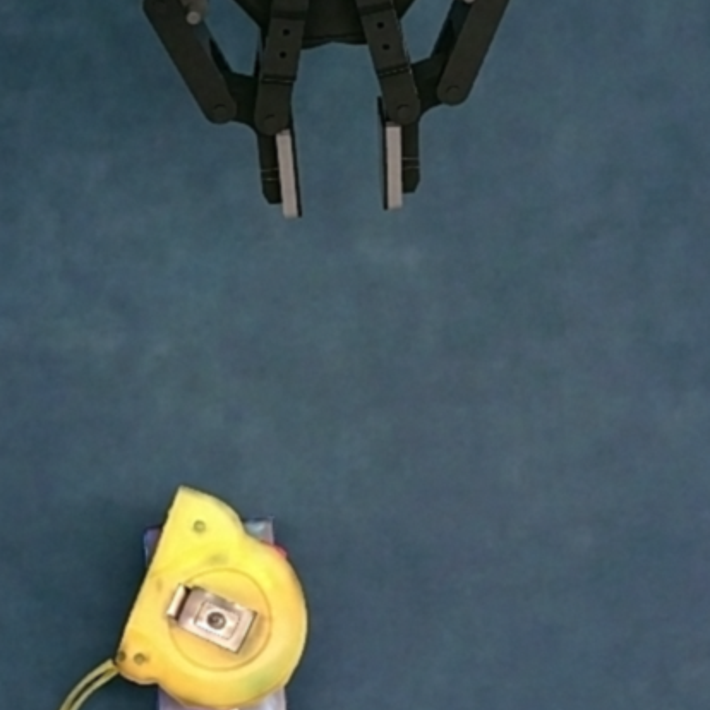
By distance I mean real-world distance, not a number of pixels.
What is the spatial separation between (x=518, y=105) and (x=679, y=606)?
0.709 ft

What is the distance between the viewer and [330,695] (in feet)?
4.436

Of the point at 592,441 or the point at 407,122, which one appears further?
the point at 592,441

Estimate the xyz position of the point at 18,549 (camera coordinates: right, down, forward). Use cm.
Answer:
(-13.5, 7.8, 136.0)

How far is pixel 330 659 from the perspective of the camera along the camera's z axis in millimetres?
1355

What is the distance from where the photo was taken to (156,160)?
54.70 inches

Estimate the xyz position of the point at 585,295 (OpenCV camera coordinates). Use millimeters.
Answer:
(94, -24, 1383)

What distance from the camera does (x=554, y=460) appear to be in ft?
4.498

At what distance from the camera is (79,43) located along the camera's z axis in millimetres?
1397

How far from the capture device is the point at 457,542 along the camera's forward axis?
136.4 centimetres

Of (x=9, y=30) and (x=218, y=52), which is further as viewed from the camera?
(x=9, y=30)

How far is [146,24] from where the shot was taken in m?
1.399

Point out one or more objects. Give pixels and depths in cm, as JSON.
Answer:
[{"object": "yellow tape measure", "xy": [222, 654], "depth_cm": 128.3}]

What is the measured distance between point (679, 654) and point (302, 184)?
24.5cm

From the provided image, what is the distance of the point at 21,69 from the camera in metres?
1.395

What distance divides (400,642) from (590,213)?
193 millimetres

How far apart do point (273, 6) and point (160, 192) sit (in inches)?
8.54
